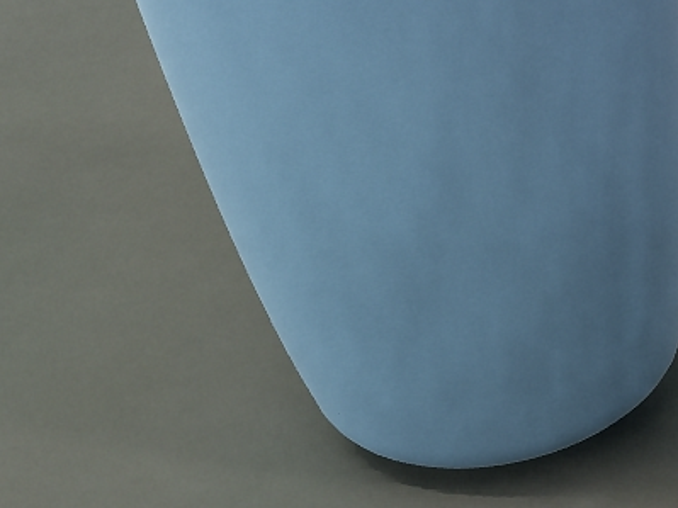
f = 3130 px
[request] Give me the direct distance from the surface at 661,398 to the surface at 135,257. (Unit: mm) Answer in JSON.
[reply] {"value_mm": 107}
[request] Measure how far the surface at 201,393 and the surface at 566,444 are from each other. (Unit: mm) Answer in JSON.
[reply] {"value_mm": 67}
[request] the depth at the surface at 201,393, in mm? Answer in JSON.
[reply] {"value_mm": 480}
